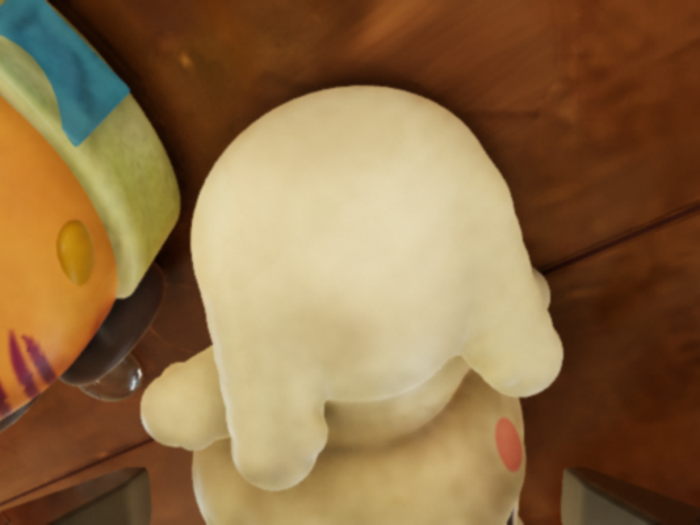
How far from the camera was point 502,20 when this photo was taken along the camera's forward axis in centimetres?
13.5

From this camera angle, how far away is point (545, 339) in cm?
13.7

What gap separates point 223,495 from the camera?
0.505ft

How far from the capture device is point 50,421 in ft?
0.826

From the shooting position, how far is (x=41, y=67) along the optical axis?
0.145 meters

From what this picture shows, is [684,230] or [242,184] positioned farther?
[684,230]

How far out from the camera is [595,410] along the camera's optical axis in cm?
18.3

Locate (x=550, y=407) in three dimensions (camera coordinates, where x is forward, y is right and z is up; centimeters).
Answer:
(18.7, 4.1, -2.9)

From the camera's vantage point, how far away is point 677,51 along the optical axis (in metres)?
0.130

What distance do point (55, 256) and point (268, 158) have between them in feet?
0.140

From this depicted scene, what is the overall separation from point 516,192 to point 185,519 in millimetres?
158

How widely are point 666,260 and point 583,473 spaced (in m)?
0.039

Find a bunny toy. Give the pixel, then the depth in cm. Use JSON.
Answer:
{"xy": [318, 261], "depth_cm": 11.6}

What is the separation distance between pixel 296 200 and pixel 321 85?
4.1 centimetres

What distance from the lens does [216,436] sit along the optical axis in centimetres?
14.5

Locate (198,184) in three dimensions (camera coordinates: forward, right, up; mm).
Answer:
(176, -29, 15)

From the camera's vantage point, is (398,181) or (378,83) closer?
(398,181)

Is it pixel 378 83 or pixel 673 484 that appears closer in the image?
pixel 378 83
